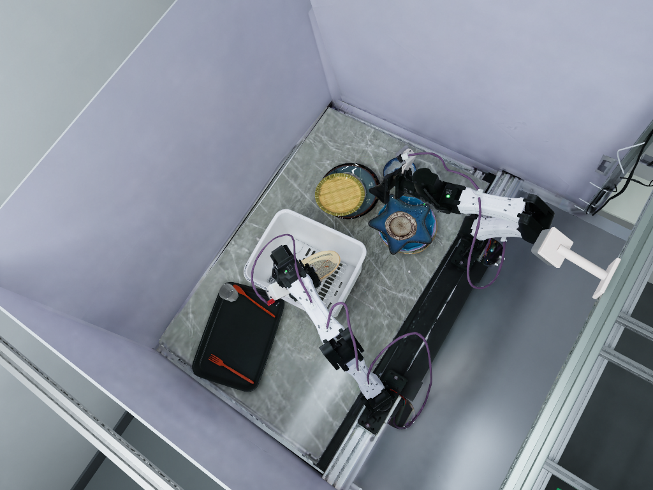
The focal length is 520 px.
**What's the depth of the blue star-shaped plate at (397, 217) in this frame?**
182 centimetres

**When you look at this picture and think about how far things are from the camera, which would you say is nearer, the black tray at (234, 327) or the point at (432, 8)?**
The point at (432, 8)

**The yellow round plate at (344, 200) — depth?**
186 centimetres

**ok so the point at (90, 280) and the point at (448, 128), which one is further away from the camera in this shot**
The point at (448, 128)

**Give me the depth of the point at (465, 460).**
155 centimetres

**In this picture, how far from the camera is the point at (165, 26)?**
123 centimetres

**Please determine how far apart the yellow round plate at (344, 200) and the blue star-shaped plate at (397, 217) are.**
20 centimetres

